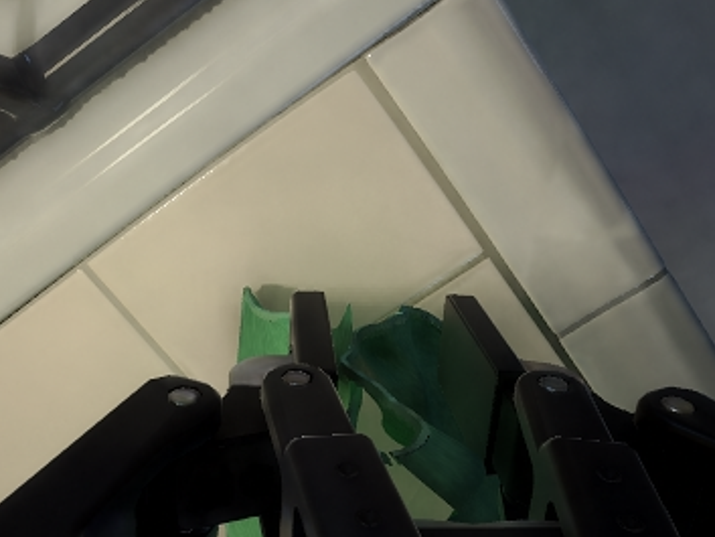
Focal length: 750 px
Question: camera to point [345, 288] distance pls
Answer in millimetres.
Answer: Roughly 260 mm.

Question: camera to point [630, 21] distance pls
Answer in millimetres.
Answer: Roughly 1152 mm.

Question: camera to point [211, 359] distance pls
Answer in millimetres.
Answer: Roughly 264 mm.

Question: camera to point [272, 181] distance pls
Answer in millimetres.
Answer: Roughly 244 mm.

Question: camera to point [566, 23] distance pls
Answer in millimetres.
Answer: Roughly 1141 mm.

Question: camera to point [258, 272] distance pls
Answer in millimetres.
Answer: Roughly 255 mm.

